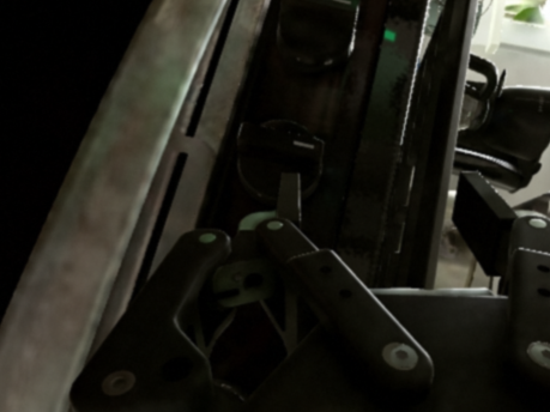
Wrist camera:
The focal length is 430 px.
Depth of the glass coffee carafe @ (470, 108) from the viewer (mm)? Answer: 766 mm
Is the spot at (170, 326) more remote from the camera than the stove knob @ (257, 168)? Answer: No
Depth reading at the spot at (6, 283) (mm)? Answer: 265 mm
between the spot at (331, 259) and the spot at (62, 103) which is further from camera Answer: The spot at (62, 103)
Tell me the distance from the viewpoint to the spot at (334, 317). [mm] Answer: 83 mm
